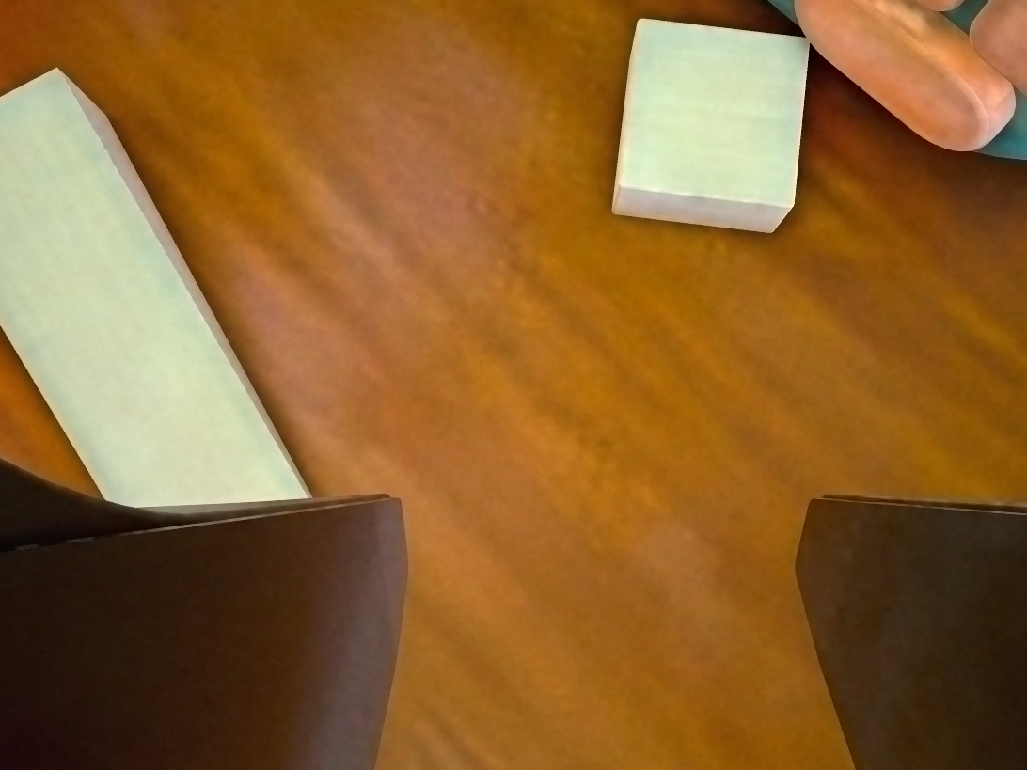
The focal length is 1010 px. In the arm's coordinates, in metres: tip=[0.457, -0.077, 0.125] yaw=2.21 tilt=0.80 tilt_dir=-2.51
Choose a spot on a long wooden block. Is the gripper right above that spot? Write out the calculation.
Long wooden block: at (30, 182)
Going straight down, the gripper lands at: (580, 532)
Offset right in the picture: about -0.089 m
Offset up in the picture: about 0.056 m
Picture right, in the arm's axes = (cos(yaw), sin(yaw)) = (cos(2.21), sin(2.21)) = (-0.597, 0.803)
Picture up, in the arm's axes = (-sin(yaw), cos(yaw)) = (-0.803, -0.597)
Move = offset right * picture right + offset up * picture up = -0.089 * (-0.597, 0.803) + 0.056 * (-0.803, -0.597) = (0.008, -0.105) m
Goal = tip + move = (0.457, -0.077) + (0.008, -0.105) = (0.465, -0.182) m
Length of the move = sqrt(0.008^2 + (-0.105)^2) = 0.105 m
Lined up (within 0.02 m)? 0.105 >= 0.02, so no
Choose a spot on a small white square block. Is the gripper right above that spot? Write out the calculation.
Small white square block: at (700, 105)
Going straight down, the gripper lands at: (580, 532)
Offset right in the picture: about 0.020 m
Offset up in the picture: about 0.069 m
Picture right, in the arm's axes = (cos(yaw), sin(yaw)) = (cos(2.21), sin(2.21)) = (-0.597, 0.803)
Picture up, in the arm's axes = (-sin(yaw), cos(yaw)) = (-0.803, -0.597)
Move = offset right * picture right + offset up * picture up = 0.020 * (-0.597, 0.803) + 0.069 * (-0.803, -0.597) = (-0.067, -0.025) m
Goal = tip + move = (0.457, -0.077) + (-0.067, -0.025) = (0.390, -0.102) m
Length of the move = sqrt((-0.067)^2 + (-0.025)^2) = 0.072 m
Lined up (within 0.02 m)? 0.072 >= 0.02, so no
